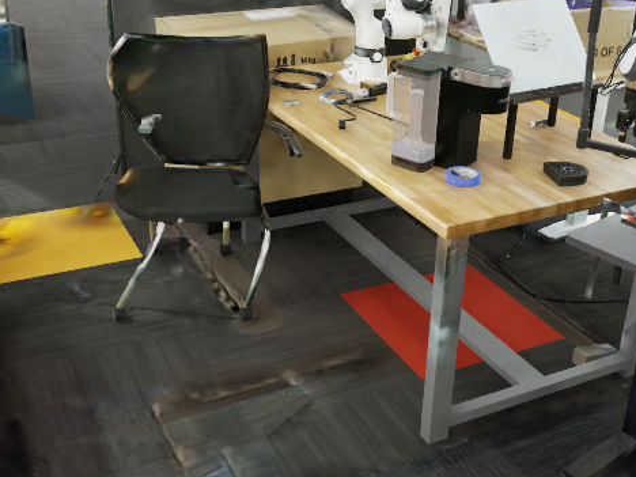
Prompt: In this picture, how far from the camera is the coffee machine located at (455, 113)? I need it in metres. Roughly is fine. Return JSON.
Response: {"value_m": 2.4}

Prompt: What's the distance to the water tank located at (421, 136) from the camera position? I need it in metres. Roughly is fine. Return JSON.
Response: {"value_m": 2.5}

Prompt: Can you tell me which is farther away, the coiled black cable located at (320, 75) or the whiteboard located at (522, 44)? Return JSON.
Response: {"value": "coiled black cable"}

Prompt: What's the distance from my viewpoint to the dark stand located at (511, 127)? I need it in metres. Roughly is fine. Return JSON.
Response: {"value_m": 2.6}

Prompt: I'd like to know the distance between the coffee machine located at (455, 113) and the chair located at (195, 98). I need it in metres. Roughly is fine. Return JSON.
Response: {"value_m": 1.1}

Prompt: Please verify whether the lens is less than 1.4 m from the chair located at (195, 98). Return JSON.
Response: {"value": false}

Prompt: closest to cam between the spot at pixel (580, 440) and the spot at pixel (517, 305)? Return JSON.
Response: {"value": "spot at pixel (580, 440)"}

